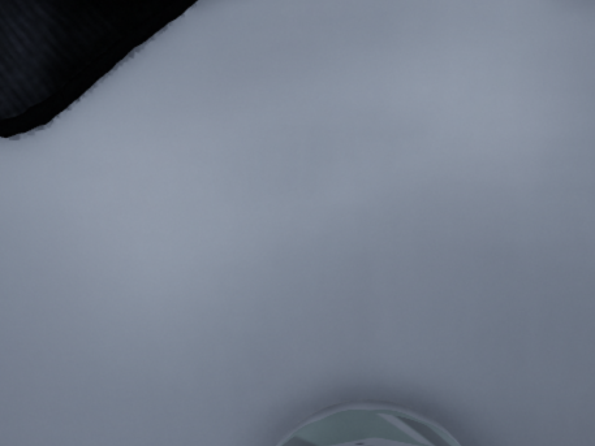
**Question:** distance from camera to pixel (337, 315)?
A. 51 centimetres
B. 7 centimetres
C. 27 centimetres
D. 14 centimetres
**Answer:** C

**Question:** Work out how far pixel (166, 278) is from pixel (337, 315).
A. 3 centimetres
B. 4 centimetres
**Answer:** B

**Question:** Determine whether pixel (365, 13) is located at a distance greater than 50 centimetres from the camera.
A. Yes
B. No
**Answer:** B

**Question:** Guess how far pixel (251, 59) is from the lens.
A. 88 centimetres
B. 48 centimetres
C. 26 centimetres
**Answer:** C

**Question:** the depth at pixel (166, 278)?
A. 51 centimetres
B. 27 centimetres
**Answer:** B

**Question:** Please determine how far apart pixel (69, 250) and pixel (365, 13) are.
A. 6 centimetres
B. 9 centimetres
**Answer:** B

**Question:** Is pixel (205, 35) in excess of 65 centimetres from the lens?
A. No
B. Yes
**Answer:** A

